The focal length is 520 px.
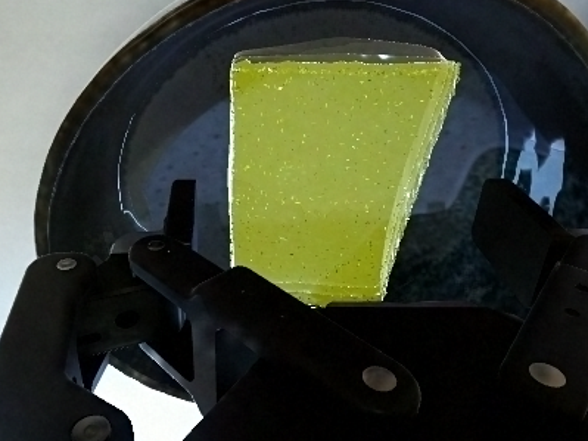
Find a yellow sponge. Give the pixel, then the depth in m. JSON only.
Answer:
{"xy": [339, 127], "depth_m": 0.173}

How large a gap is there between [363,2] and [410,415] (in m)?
0.128

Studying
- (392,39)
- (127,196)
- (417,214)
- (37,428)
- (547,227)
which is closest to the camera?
(37,428)

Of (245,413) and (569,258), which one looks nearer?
(245,413)

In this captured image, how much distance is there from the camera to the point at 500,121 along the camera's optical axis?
0.193 meters

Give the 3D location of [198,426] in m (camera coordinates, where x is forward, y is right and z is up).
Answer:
(0.076, -0.014, -0.030)

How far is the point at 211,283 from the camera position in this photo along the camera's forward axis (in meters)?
0.093

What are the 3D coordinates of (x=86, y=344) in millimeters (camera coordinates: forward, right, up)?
(107, -44, -26)

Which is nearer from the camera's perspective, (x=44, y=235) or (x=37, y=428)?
(x=37, y=428)

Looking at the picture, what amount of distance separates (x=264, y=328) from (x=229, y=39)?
0.113 metres

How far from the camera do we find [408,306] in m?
0.105

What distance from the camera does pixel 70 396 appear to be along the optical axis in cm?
7.4

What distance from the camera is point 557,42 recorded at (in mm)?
141

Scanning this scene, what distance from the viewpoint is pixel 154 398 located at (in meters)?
0.342

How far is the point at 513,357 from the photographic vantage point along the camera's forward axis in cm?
8.3

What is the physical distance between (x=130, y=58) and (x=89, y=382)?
0.074 metres

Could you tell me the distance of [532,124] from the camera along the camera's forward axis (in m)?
0.182

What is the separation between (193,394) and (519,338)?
63 mm
